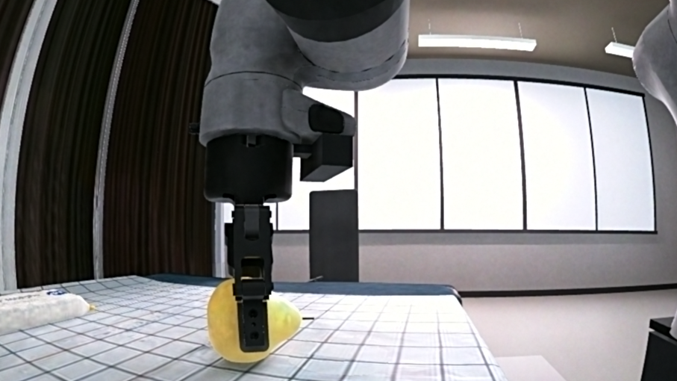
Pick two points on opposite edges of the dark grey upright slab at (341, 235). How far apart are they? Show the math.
Actual size ≈ 21.8 cm
Edge pixels: (309, 235), (359, 235)
Apparent size = 359 − 309 = 50 px
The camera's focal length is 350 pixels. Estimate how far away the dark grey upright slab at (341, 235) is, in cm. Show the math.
Depth = focal length × actual size ÷ apparent size = 350 × 21.8 ÷ 50 = 152.6 cm
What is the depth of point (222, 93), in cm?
23.9
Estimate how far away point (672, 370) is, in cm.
24.9
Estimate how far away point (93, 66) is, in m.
0.682
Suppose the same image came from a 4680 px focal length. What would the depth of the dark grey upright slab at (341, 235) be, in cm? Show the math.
Depth = focal length × actual size ÷ apparent size = 4680 × 21.8 ÷ 50 = 2040.5 cm
